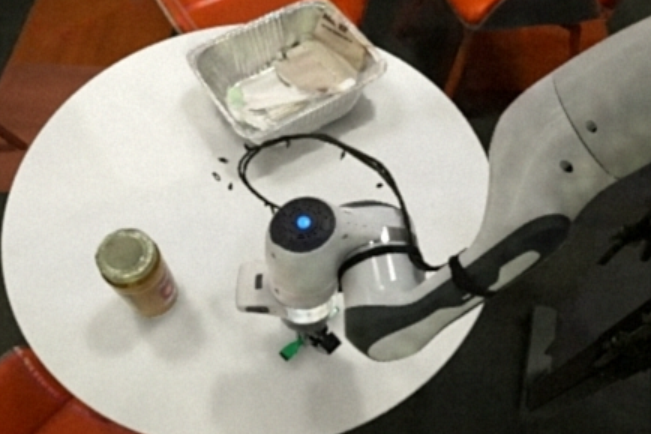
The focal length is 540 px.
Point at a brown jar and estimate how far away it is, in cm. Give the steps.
Location: (156, 302)
Endpoints: (121, 300), (172, 272)
Size in the image = sqrt((172 - 121)^2 + (300 - 272)^2) = 58 px
Actual size ≈ 8.6 cm
Depth = focal length * actual size / size in the image = 540 * 8.6 / 58 = 80.1 cm
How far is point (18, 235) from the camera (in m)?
0.963
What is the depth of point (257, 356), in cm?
87.6
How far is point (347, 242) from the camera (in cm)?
57.8
